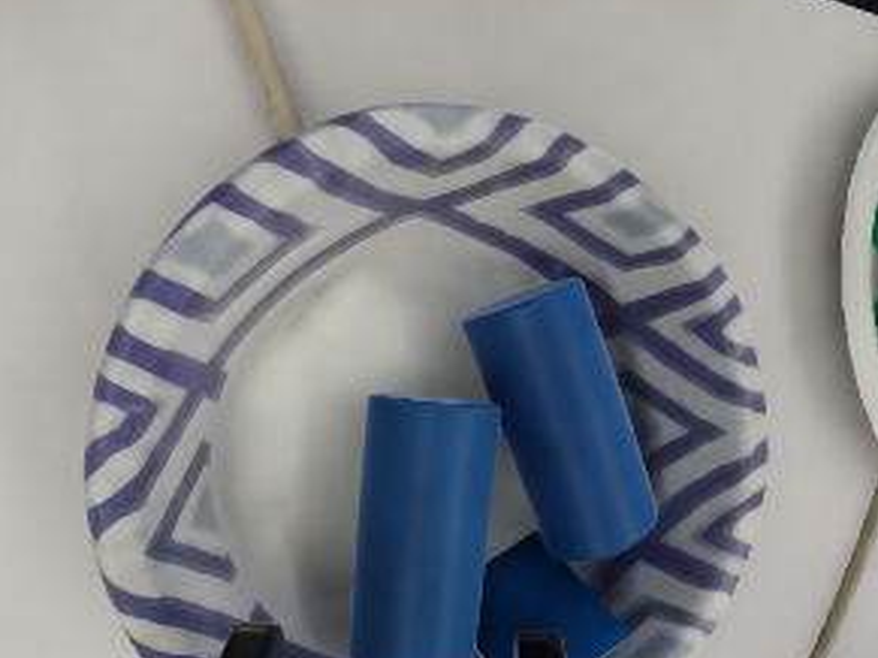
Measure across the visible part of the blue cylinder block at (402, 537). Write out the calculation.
Physical size ≈ 2.7 cm
Edges: (356, 533), (485, 545)
Apparent size = sqrt((485 - 356)^2 + (545 - 533)^2) = 130 px
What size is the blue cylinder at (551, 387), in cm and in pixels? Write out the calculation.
Physical size ≈ 6.2 cm
Edges: (518, 293), (610, 554)
Apparent size = sqrt((610 - 518)^2 + (554 - 293)^2) = 277 px
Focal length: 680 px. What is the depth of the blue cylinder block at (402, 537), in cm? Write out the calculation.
Distance from the camera = focal length * physical size / apparent size = 680 * 2.7 / 130 = 14.1 cm
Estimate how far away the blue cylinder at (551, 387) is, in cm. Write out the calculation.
Distance from the camera = focal length * physical size / apparent size = 680 * 6.2 / 277 = 15.2 cm
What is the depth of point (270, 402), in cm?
14.8
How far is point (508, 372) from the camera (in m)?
0.143
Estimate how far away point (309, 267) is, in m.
0.138
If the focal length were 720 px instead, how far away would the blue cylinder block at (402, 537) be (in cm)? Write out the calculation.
Distance from the camera = focal length * physical size / apparent size = 720 * 2.7 / 130 = 15.0 cm
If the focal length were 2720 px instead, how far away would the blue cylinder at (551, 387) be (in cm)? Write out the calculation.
Distance from the camera = focal length * physical size / apparent size = 2720 * 6.2 / 277 = 60.9 cm
